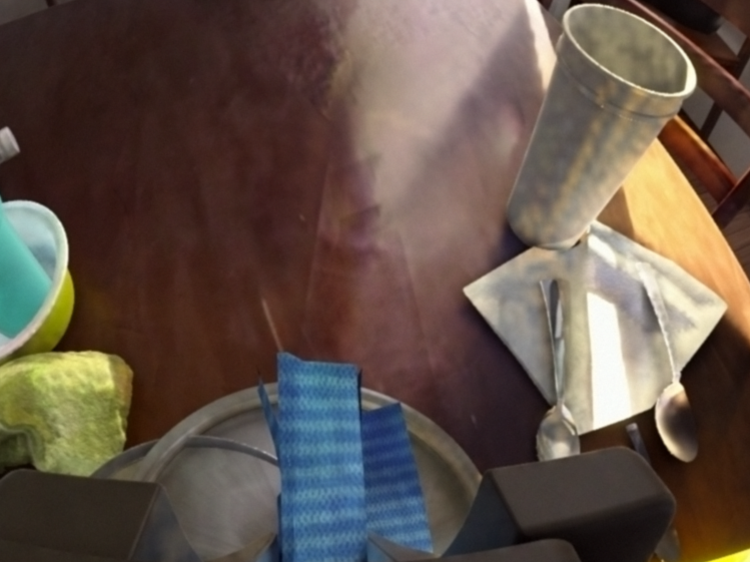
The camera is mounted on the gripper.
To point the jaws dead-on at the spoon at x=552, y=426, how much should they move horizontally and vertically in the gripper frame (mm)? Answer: The alignment correction needed for the spoon at x=552, y=426 in the tool frame is 166 mm to the right and 78 mm down.
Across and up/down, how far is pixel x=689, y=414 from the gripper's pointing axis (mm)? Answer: To center pixel x=689, y=414 on the tool axis, the gripper moves 284 mm to the right and 76 mm down.
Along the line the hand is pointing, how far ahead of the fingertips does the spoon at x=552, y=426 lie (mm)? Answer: 144 mm.
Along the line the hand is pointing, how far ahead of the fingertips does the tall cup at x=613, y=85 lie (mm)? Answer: 138 mm.
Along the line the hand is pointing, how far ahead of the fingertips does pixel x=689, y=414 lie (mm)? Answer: 128 mm.
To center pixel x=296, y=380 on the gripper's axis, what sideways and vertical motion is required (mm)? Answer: To center pixel x=296, y=380 on the tool axis, the gripper moves 6 mm to the left and 52 mm up.
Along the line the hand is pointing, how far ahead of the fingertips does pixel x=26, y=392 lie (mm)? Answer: 123 mm.
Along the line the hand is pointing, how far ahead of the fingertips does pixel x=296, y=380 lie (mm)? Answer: 17 mm.
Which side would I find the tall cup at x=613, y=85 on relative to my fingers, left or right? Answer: Confirmed: right.
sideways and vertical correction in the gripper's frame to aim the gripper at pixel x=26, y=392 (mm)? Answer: Aligning the claw with pixel x=26, y=392 in gripper coordinates takes 169 mm to the left and 35 mm down.
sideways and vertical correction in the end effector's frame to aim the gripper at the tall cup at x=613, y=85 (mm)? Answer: The gripper should go 164 mm to the right and 143 mm up.
